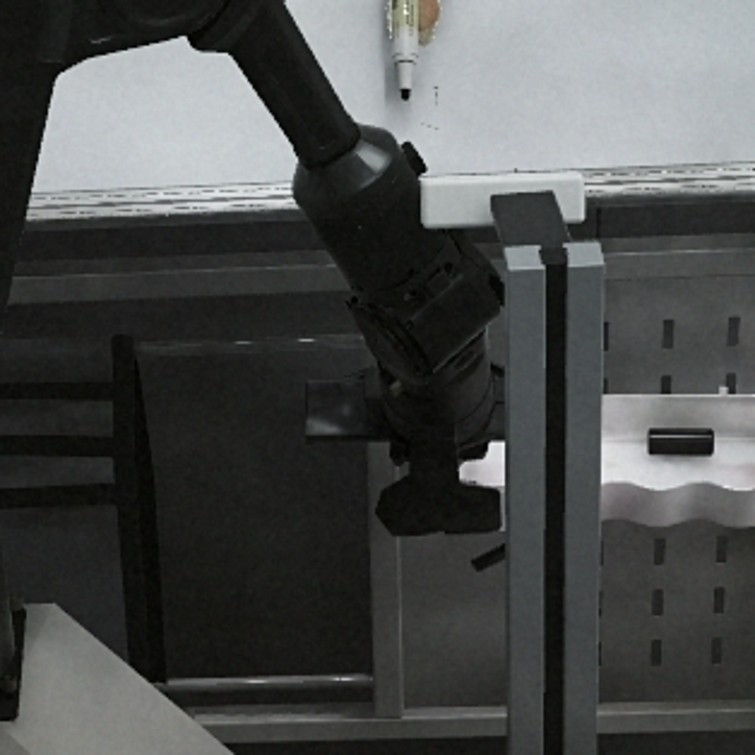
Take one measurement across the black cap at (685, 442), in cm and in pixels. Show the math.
True span: about 3.7 cm
Endpoints: (647, 442), (714, 442)
Apparent span = 714 - 647 = 67 px
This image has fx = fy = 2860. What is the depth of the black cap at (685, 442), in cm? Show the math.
Distance = focal length * true span / apparent span = 2860 * 3.7 / 67 = 157.9 cm
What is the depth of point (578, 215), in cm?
132.9
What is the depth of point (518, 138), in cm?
166.5
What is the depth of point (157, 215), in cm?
166.7
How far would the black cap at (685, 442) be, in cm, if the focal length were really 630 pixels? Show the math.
Distance = focal length * true span / apparent span = 630 * 3.7 / 67 = 34.8 cm
